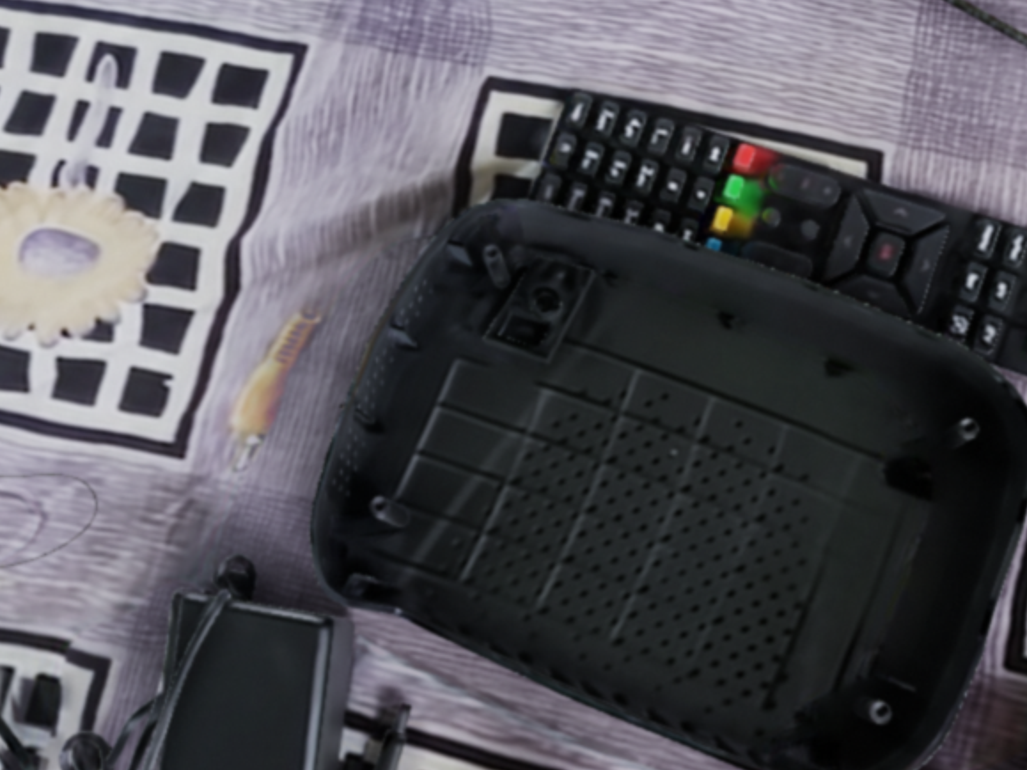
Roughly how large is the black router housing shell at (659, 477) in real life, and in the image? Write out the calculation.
Actual size ≈ 18.7 cm
Opposite edges: (362, 355), (993, 614)
Apparent size = sqrt((993 - 362)^2 + (614 - 355)^2) = 682 px
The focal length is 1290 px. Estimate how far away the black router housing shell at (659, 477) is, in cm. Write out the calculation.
Distance from the camera = focal length * actual size / apparent size = 1290 * 18.7 / 682 = 35.4 cm
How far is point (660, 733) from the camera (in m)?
0.35
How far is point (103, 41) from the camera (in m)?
0.42
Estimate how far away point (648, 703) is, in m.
0.36
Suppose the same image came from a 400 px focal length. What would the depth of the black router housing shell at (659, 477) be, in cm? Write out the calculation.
Distance from the camera = focal length * actual size / apparent size = 400 * 18.7 / 682 = 11.0 cm
